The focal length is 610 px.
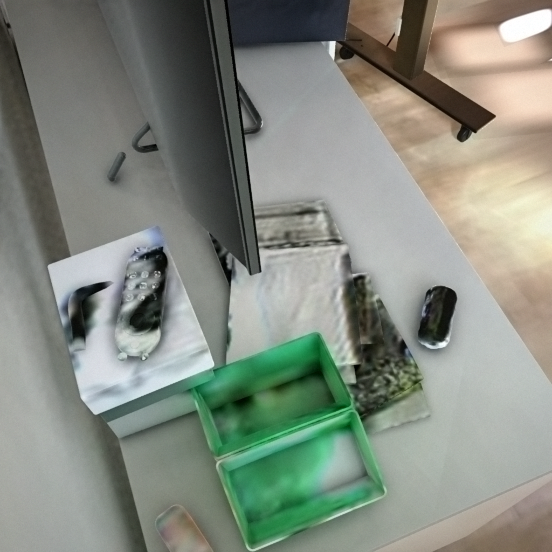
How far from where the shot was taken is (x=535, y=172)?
5.341ft

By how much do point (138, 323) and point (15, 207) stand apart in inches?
11.59

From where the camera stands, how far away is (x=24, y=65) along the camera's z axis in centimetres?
95.7

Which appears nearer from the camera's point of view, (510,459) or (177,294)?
(177,294)

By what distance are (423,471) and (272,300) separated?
247 millimetres

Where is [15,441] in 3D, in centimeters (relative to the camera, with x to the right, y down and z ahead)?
(-16.1, 10.2, 37.9)

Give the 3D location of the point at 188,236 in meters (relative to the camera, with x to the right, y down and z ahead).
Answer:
(-0.111, -0.050, 0.780)

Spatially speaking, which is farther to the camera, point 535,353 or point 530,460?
point 535,353

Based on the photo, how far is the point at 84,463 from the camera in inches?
22.11

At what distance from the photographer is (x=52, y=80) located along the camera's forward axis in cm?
93.8

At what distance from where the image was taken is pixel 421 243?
770 millimetres

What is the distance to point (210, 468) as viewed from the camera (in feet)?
2.05

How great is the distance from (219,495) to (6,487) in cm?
31.2

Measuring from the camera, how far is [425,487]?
613 millimetres

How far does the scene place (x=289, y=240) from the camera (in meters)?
0.76

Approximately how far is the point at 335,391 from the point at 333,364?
0.183ft

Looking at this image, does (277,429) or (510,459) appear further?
(510,459)
